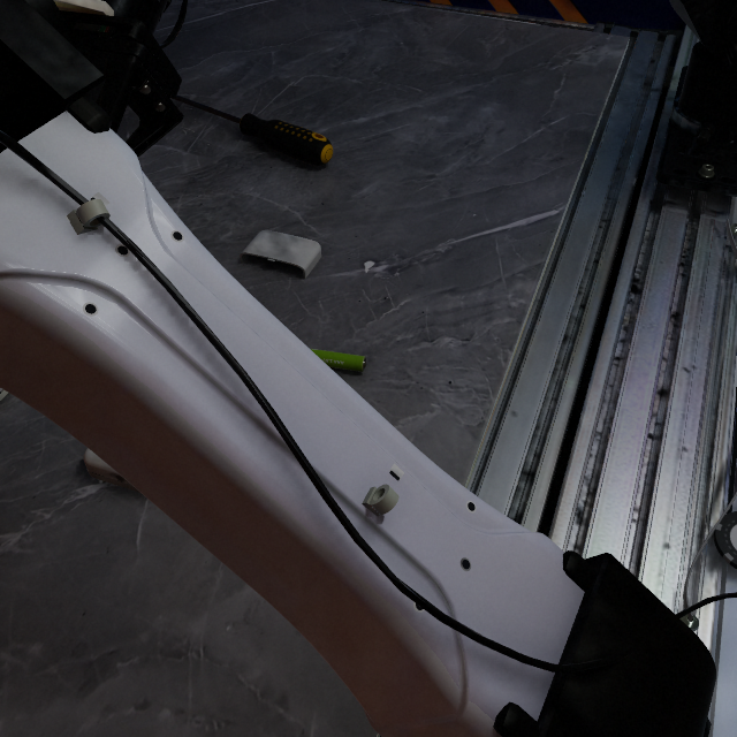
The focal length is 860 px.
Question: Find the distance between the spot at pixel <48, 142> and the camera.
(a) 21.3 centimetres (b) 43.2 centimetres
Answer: a

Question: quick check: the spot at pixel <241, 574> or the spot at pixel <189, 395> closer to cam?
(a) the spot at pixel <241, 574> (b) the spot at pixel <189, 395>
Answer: b

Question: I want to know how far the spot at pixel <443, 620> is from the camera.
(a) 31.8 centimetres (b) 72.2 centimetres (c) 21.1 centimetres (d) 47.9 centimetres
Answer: c

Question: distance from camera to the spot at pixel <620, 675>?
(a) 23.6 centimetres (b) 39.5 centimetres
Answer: a

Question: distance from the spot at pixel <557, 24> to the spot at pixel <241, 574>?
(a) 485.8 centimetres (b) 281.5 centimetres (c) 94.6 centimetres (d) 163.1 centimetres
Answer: c

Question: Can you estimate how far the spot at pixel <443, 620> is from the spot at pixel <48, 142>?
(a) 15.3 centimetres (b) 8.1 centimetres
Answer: a

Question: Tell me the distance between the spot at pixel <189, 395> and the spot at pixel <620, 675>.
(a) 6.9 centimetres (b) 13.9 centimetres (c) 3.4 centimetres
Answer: b

